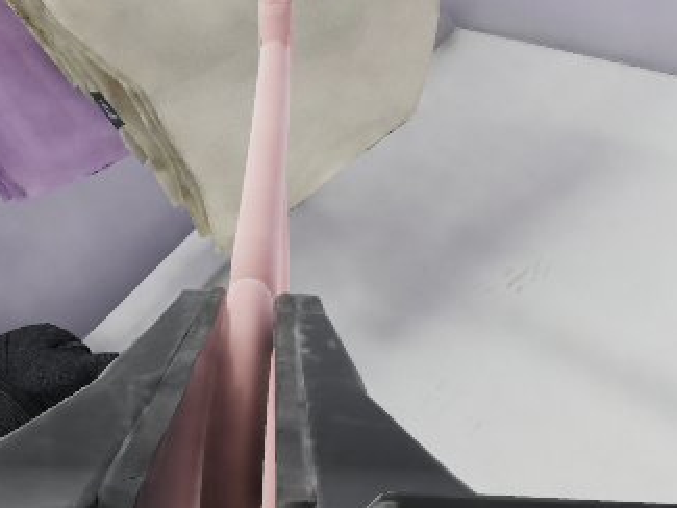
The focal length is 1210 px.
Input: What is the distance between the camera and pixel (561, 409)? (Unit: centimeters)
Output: 61.3 cm
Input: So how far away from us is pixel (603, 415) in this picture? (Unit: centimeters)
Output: 59.9 cm
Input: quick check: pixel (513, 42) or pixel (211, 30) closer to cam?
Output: pixel (211, 30)
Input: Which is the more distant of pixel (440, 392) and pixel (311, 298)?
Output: pixel (440, 392)
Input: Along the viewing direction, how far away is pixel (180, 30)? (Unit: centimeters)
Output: 58.6 cm
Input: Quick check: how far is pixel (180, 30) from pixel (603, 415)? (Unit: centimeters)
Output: 28.0 cm
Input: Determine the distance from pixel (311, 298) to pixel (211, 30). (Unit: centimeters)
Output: 47.0 cm
